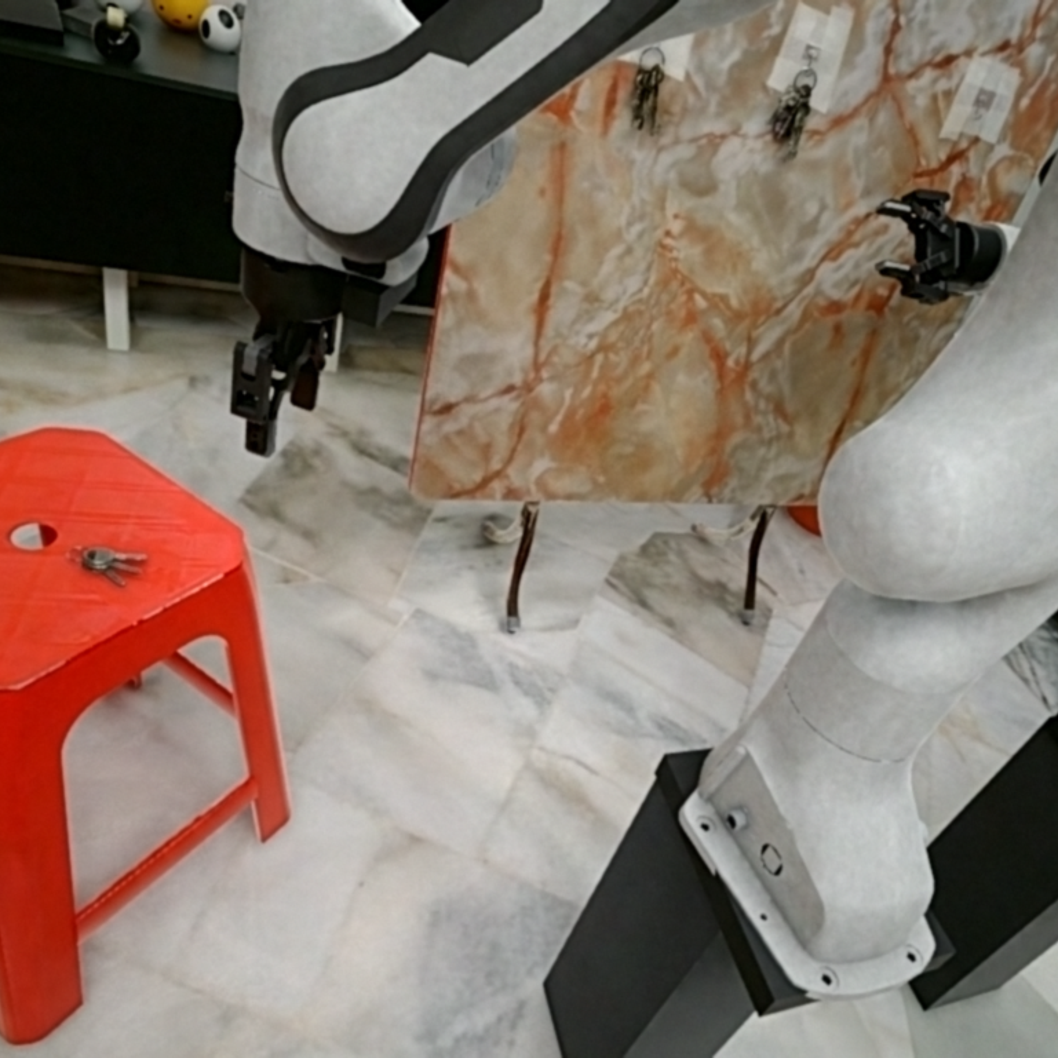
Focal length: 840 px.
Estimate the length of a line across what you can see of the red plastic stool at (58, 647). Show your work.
Real span: about 48.0 cm
Edge pixels: (25, 432), (101, 925)
Span in the image = sqrt((101 - 25)^2 + (925 - 432)^2) = 499 px
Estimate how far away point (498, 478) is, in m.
1.29
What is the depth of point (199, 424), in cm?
163.7
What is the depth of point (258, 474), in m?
1.57
